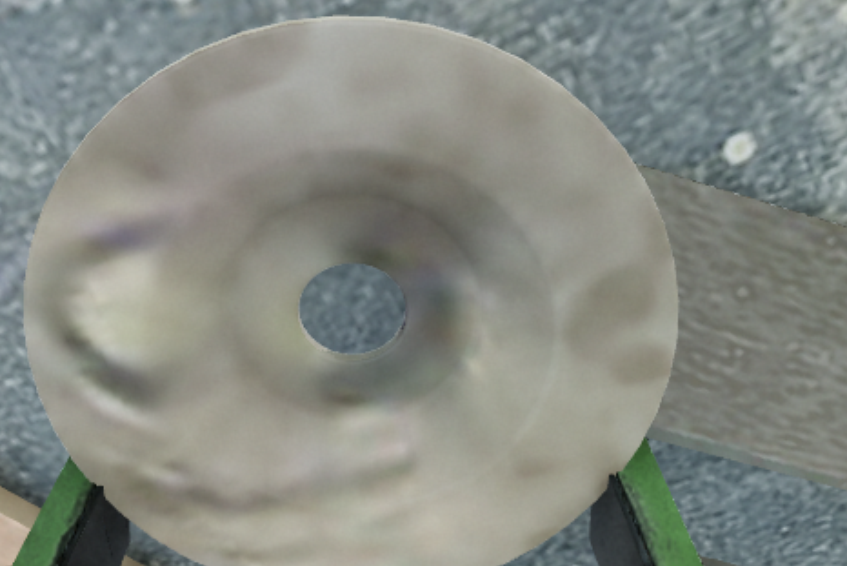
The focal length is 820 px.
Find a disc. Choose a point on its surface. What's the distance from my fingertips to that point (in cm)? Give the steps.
Where the fingertips would meet: pixel (359, 447), depth ≈ 16.0 cm
Disc: pixel (544, 286), depth ≈ 12.5 cm
Ahead = object depth - fingertip depth = 12.5 - 16.0 = -3.5 cm
Right of the fingertips ≈ 2.8 cm
Down from the fingertips ≈ -3.4 cm
Distance = √(ahead² + right² + down²) = √((-3.5)² + 2.8² + (-3.4)²) = 5.6 cm
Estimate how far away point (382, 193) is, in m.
0.128
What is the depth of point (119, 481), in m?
0.135
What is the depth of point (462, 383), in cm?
14.0
